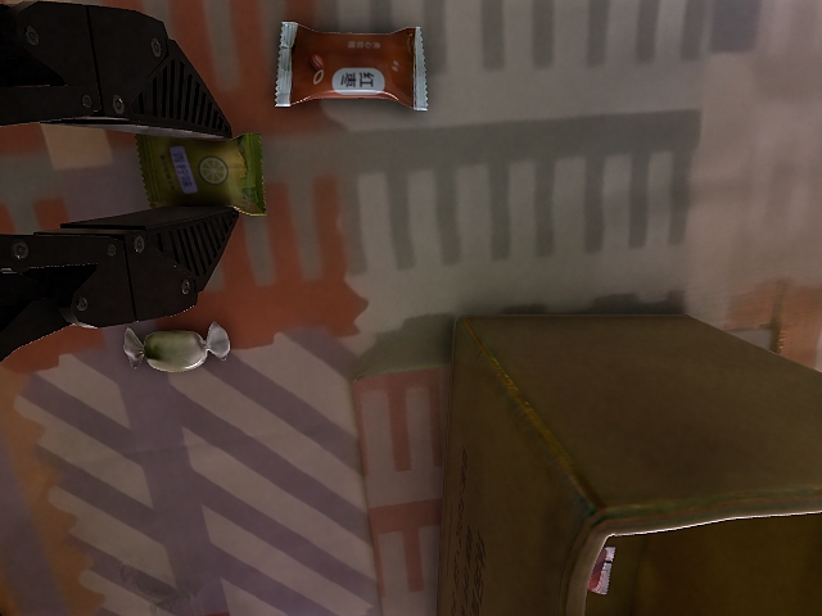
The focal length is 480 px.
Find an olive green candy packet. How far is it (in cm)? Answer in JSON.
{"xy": [215, 166], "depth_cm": 18.4}
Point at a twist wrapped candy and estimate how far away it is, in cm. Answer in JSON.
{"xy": [185, 345], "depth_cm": 23.2}
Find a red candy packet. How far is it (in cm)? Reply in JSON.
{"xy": [362, 60], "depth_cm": 20.3}
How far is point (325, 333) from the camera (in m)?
0.251
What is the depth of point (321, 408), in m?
0.263
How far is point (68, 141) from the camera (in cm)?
21.2
